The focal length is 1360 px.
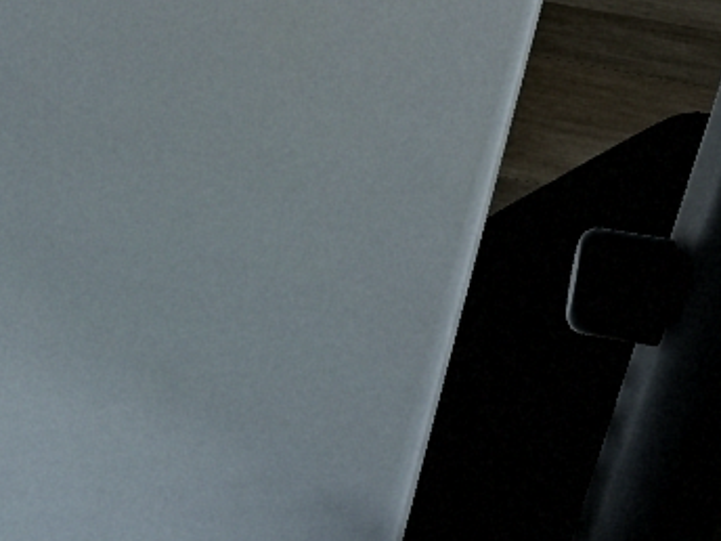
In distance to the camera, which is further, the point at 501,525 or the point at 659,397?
the point at 501,525

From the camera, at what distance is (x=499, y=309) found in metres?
1.049

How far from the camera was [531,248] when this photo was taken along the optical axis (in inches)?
42.53

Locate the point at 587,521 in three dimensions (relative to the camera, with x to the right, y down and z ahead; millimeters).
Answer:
(47, 52, 290)

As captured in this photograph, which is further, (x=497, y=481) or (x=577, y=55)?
(x=577, y=55)

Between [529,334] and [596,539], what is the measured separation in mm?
771

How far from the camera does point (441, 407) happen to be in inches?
40.73

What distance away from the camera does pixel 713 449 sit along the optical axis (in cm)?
22.6

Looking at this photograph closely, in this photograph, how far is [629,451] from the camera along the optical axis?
0.246 metres

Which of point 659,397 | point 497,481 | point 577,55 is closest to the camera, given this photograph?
point 659,397

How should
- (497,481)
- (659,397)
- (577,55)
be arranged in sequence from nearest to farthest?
(659,397) → (497,481) → (577,55)

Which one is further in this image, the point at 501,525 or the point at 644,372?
the point at 501,525

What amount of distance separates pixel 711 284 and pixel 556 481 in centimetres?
85.4

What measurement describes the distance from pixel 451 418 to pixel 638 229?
0.214 meters

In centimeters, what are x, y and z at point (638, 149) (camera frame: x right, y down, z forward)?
(22.8, -9.9, 114.6)

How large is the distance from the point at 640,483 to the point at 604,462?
0.033m

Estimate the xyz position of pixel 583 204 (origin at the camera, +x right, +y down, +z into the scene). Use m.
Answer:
(0.177, -0.053, 1.107)

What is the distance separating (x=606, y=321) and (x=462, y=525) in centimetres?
85.4

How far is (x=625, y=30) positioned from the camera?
63.81 inches

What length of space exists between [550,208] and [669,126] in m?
0.133

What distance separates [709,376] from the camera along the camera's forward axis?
0.214m

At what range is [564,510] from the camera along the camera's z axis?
41.06 inches

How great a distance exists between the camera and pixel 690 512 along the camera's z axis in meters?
0.242
